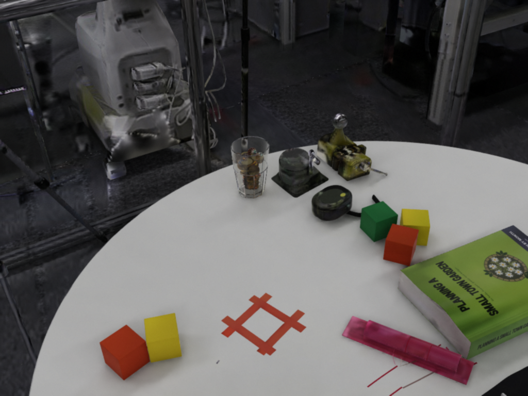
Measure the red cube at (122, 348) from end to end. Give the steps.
True size ≈ 6.8 cm
Edges: (112, 334), (138, 369)
Apparent size = √((138 − 112)² + (369 − 334)²) = 44 px
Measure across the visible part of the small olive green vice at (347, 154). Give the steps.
True size ≈ 8.6 cm
Edges: (330, 167), (362, 144)
Apparent size = √((362 − 330)² + (167 − 144)²) = 39 px
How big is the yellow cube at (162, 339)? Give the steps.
True size ≈ 6.9 cm
Edges: (158, 316), (166, 359)
Apparent size = √((166 − 158)² + (359 − 316)²) = 44 px
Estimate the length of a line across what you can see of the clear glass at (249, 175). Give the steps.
True size ≈ 13.0 cm
Edges: (249, 136), (249, 198)
Apparent size = 198 − 136 = 62 px
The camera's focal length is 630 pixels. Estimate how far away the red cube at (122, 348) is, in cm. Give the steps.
Distance = focal length × true size ÷ apparent size = 630 × 6.8 ÷ 44 = 97.4 cm
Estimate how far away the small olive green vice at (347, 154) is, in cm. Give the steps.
Distance = focal length × true size ÷ apparent size = 630 × 8.6 ÷ 39 = 138.9 cm
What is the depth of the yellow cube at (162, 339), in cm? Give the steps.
Distance = focal length × true size ÷ apparent size = 630 × 6.9 ÷ 44 = 98.8 cm
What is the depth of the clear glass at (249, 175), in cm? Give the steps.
Distance = focal length × true size ÷ apparent size = 630 × 13.0 ÷ 62 = 132.1 cm
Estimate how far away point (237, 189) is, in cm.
133.9
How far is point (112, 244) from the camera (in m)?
1.207
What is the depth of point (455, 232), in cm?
121.2
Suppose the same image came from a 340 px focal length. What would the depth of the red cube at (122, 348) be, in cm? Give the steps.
Distance = focal length × true size ÷ apparent size = 340 × 6.8 ÷ 44 = 52.5 cm
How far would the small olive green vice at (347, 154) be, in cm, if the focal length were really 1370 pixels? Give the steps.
Distance = focal length × true size ÷ apparent size = 1370 × 8.6 ÷ 39 = 302.1 cm
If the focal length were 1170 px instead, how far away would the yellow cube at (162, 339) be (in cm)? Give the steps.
Distance = focal length × true size ÷ apparent size = 1170 × 6.9 ÷ 44 = 183.5 cm
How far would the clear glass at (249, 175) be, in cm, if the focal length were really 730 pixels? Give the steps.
Distance = focal length × true size ÷ apparent size = 730 × 13.0 ÷ 62 = 153.1 cm
